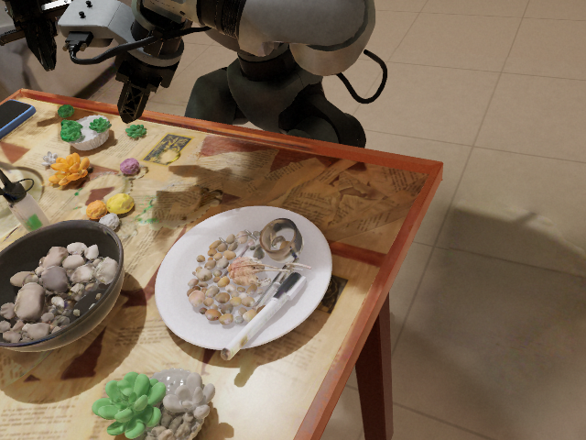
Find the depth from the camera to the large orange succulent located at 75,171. 688 millimetres
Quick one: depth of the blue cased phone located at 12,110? 827 millimetres
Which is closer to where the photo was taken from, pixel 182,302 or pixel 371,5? pixel 371,5
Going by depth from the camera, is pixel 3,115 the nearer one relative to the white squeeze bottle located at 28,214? no
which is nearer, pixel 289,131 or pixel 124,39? pixel 124,39
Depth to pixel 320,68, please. 432 millimetres
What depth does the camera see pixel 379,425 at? 967 millimetres
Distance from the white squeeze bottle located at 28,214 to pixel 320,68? 392 millimetres
